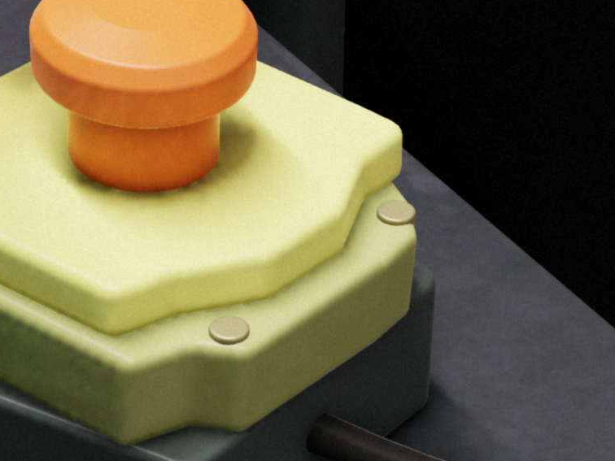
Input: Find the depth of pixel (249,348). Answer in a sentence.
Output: It's roughly 58.0 cm from the lens.
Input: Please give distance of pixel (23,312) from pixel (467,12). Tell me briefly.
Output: roughly 79.3 cm
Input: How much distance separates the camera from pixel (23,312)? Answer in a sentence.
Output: That's 58.7 cm.
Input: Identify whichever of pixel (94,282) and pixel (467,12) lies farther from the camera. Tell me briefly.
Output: Probably pixel (467,12).
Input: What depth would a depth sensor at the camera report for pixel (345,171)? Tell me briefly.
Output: Somewhere near 60.8 cm.
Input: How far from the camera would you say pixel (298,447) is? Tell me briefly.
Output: 61.1 cm or so.
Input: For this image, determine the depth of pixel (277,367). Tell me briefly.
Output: Looks like 58.9 cm.
